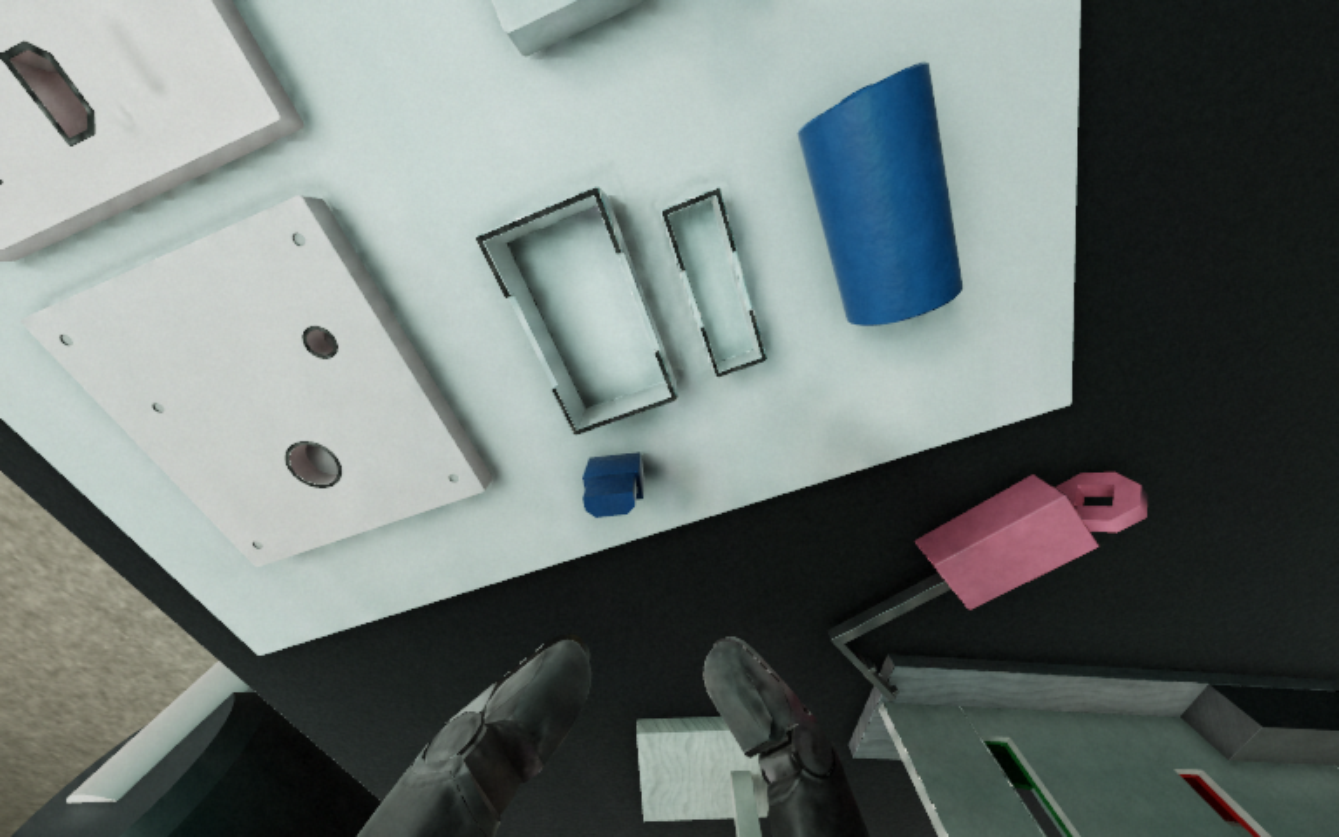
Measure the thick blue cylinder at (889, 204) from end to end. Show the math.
True span ≈ 5.7 cm
Opposite edges: (860, 89), (917, 315)
Apparent span = √((917 - 860)² + (315 - 89)²) = 233 px
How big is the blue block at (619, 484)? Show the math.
True span ≈ 2.1 cm
Opposite edges: (584, 488), (642, 482)
Apparent span = √((642 - 584)² + (488 - 482)²) = 58 px
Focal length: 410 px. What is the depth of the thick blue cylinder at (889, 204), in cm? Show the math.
Distance = focal length · true span / apparent span = 410 · 5.7 / 233 = 10.0 cm
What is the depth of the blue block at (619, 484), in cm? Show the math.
Distance = focal length · true span / apparent span = 410 · 2.1 / 58 = 14.8 cm
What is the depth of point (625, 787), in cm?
26.5
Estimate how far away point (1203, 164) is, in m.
0.136
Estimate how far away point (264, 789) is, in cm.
30.7
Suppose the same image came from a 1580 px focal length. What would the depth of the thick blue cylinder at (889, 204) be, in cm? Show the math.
Distance = focal length · true span / apparent span = 1580 · 5.7 / 233 = 38.7 cm
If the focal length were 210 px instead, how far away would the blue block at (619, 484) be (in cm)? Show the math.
Distance = focal length · true span / apparent span = 210 · 2.1 / 58 = 7.6 cm
